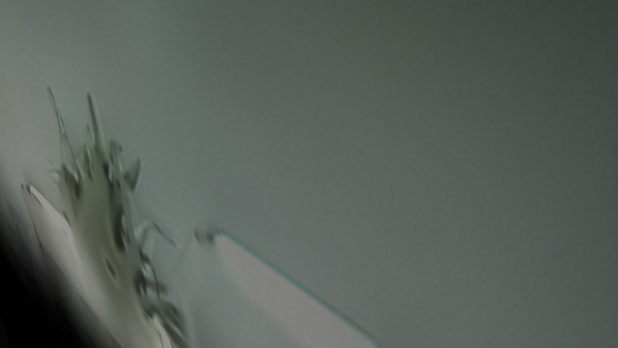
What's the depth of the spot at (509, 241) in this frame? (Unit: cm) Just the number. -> 15.2
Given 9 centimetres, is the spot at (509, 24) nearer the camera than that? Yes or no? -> no
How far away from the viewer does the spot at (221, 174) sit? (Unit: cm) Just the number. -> 26.7
